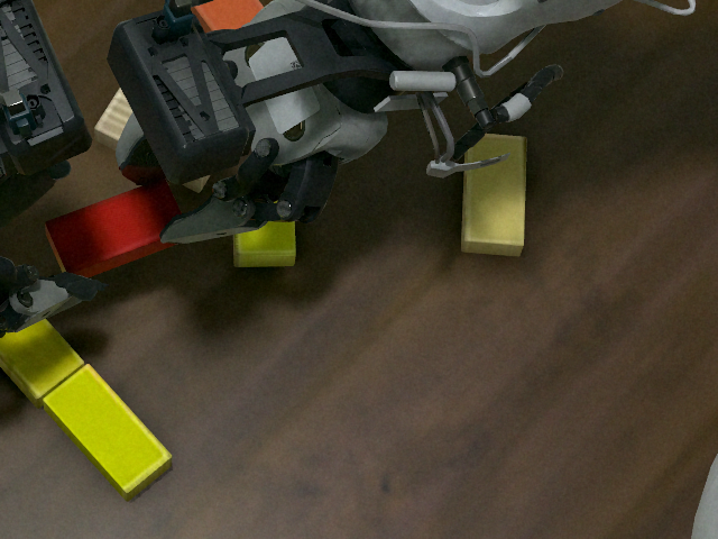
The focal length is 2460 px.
depth to the long yellow block at pixel (85, 404) (inches)	45.4
the point at (281, 485) depth (inches)	45.7
straight-line distance the long yellow block at pixel (85, 404) to the red block at pixel (88, 238) (inches)	3.1
